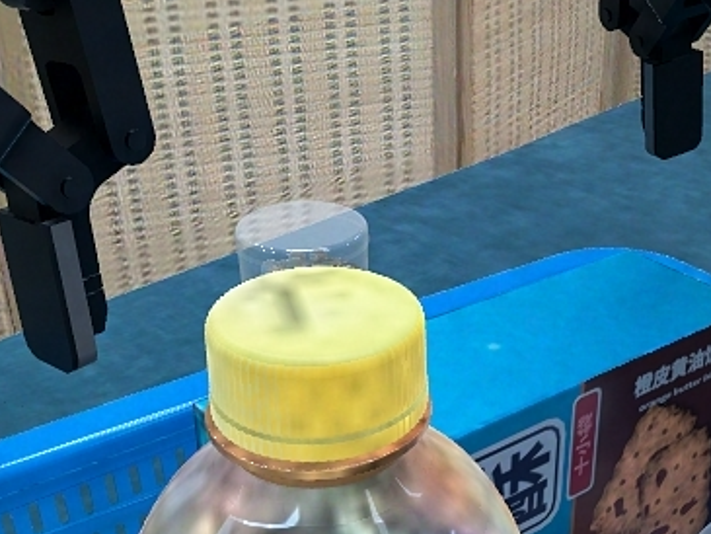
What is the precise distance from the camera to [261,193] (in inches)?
48.28

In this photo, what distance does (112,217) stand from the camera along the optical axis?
1174 mm

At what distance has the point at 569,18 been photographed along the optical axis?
149.6 centimetres

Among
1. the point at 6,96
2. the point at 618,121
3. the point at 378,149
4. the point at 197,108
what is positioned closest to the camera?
the point at 6,96

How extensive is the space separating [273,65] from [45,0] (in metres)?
0.948

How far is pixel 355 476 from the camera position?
0.142m

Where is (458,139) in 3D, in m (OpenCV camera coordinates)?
(0.126, -0.155, 1.292)

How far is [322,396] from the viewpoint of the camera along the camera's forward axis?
0.437 feet

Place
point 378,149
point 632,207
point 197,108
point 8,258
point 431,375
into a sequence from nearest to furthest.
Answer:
1. point 8,258
2. point 431,375
3. point 632,207
4. point 197,108
5. point 378,149

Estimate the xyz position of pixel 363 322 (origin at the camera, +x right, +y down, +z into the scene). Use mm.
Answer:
(1, 7, 141)

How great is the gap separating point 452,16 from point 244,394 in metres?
1.134

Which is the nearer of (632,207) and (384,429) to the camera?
(384,429)

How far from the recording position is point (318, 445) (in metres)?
0.136

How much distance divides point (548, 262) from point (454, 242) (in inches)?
10.84

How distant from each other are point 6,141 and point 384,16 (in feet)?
3.303

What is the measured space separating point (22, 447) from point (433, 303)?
0.500 feet

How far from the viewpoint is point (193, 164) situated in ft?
3.885

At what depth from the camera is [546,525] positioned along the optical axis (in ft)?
0.960

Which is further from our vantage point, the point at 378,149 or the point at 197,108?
the point at 378,149

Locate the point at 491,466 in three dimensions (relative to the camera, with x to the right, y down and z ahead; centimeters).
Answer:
(3.5, 5.1, 27.0)

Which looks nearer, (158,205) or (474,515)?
(474,515)

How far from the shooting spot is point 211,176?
3.926 feet

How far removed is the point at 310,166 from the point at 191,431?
908mm
